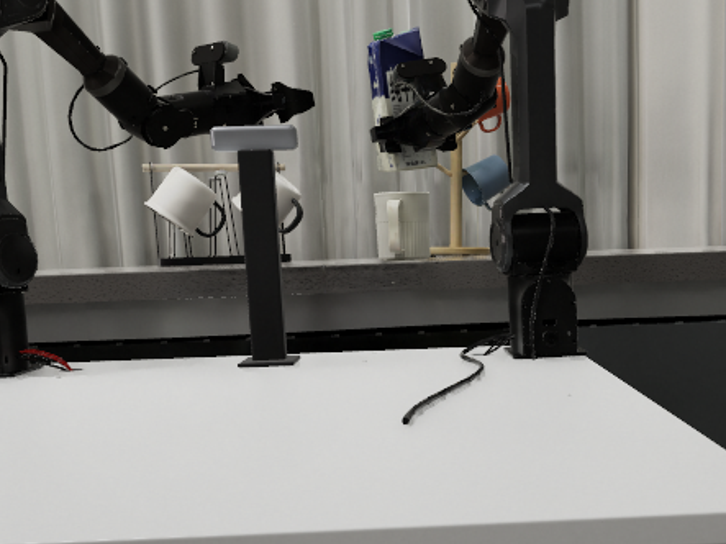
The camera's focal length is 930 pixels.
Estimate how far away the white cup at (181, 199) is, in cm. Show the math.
Real size ~ 12.3 cm
Opposite edges: (160, 183), (220, 229)
Size in pixels = sqrt((220 - 160)**2 + (229 - 183)**2) = 76 px
Depth = focal length * real size / size in pixels = 930 * 12.3 / 76 = 150.5 cm
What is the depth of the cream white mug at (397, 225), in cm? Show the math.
Real size ~ 7.7 cm
Opposite edges: (376, 226), (429, 225)
Size in pixels = sqrt((429 - 376)**2 + (226 - 225)**2) = 53 px
Depth = focal length * real size / size in pixels = 930 * 7.7 / 53 = 135.1 cm
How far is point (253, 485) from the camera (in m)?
0.491
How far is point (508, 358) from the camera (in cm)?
100.1
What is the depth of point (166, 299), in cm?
122.7
